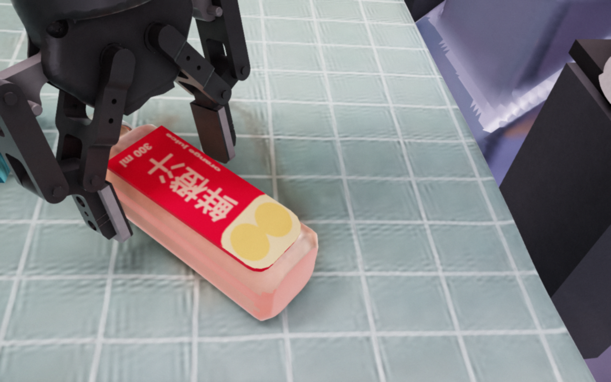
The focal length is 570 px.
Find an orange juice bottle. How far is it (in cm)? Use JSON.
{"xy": [224, 238], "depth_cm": 28.1}
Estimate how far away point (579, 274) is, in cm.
52.7
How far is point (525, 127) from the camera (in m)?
0.70
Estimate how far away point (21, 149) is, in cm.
23.4
